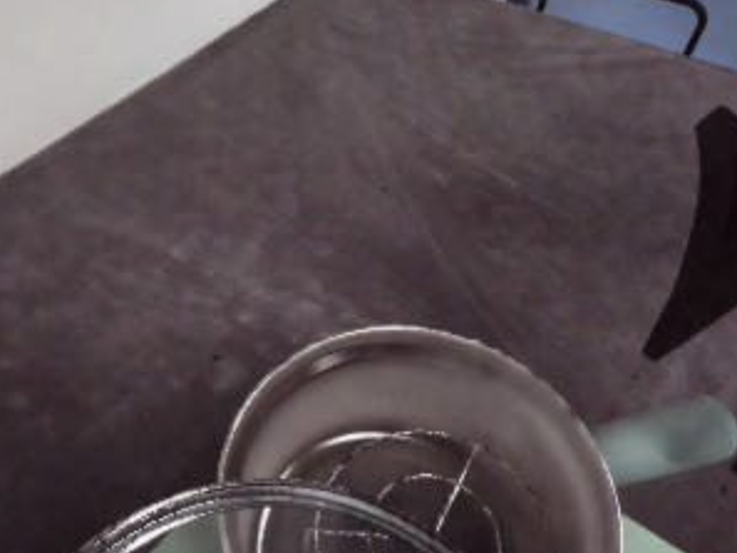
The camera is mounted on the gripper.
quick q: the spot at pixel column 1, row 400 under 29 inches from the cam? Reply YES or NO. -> YES
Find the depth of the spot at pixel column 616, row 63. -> about 29.8 inches
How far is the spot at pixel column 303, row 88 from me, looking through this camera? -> about 27.0 inches
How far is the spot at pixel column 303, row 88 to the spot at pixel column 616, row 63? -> about 13.5 inches
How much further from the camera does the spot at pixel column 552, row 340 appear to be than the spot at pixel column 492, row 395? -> about 6.9 inches
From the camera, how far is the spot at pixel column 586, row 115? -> about 27.1 inches
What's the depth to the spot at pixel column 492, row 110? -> about 26.9 inches
